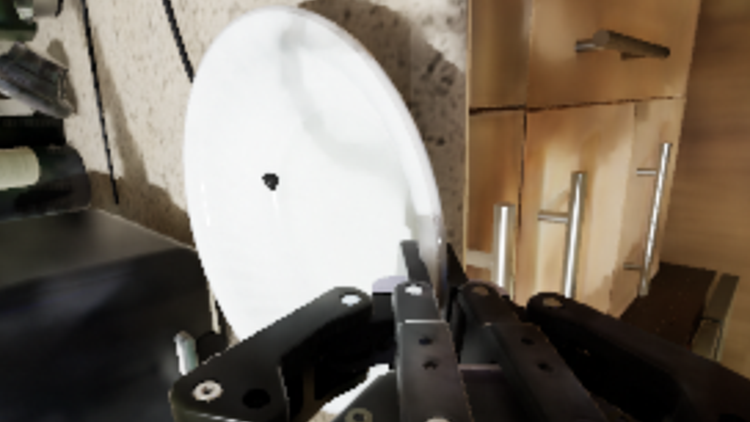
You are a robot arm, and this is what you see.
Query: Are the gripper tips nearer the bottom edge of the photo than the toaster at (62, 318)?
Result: No.
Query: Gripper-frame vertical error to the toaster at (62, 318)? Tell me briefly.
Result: It's 7.4 cm down in the gripper's frame.
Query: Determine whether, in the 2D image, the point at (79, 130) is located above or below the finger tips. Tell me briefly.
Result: The point at (79, 130) appears above the finger tips in the 2D image.
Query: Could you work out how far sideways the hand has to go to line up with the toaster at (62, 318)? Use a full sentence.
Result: The off-center distance of the toaster at (62, 318) from the gripper centerline is 20.8 cm left.
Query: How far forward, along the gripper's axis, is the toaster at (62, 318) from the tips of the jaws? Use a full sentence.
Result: The approach-axis offset between the TCP and the toaster at (62, 318) is 7.8 cm.
